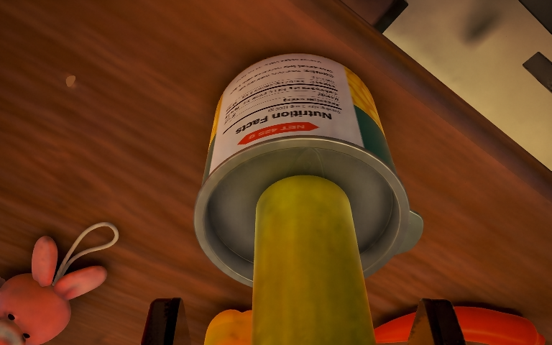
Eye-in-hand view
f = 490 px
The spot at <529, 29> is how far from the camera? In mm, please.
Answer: 955mm
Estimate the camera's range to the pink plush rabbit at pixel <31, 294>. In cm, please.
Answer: 23.0cm
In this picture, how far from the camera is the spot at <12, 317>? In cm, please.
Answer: 22.6cm
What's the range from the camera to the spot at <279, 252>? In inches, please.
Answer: 4.8in
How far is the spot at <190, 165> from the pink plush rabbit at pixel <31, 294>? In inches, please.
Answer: 4.1in
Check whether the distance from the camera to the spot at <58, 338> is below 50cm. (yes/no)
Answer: Yes
